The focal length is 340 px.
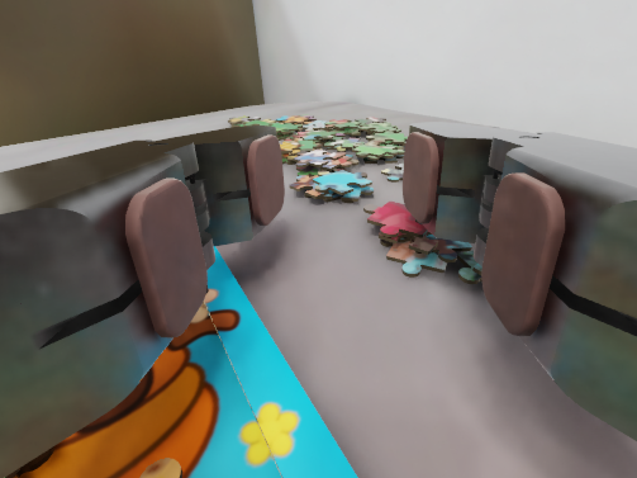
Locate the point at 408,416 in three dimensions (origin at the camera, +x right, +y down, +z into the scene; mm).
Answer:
(23, 45, 84)

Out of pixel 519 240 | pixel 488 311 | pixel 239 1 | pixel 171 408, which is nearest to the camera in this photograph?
pixel 519 240

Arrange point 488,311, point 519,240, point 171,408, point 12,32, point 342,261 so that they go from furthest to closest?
point 12,32 → point 342,261 → point 488,311 → point 171,408 → point 519,240

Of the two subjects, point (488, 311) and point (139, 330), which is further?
point (488, 311)

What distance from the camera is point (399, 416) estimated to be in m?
0.084

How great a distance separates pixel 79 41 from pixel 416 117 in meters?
0.416

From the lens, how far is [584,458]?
0.072 metres

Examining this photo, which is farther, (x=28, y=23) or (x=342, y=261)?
(x=28, y=23)

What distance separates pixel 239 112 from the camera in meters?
0.429

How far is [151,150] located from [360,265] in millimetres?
86

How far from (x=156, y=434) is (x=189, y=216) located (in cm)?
5.2

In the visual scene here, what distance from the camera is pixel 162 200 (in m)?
0.064

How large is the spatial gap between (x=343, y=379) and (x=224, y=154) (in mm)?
75

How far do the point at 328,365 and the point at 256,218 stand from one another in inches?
2.12

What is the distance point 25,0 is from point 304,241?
47.0 cm

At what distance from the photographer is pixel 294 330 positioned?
0.111 metres

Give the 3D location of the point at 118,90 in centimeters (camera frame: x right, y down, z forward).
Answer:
(-26.7, -19.9, 47.7)

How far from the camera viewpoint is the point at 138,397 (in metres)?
0.090

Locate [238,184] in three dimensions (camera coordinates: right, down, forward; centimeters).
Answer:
(-2.5, -1.7, 11.0)

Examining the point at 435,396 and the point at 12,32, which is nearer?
the point at 435,396

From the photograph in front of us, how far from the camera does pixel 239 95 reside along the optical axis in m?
0.590

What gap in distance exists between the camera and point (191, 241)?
0.076 meters

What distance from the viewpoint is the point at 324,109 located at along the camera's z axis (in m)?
0.429
